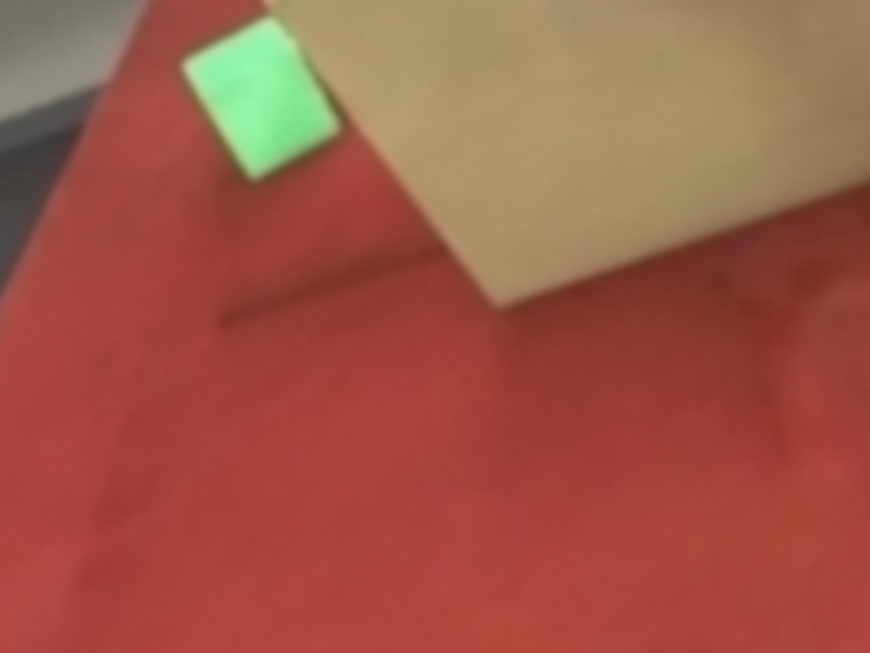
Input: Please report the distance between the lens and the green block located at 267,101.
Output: approx. 57.6 centimeters
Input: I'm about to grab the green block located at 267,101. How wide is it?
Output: approx. 5.6 centimeters
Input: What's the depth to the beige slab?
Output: approx. 29.2 centimeters
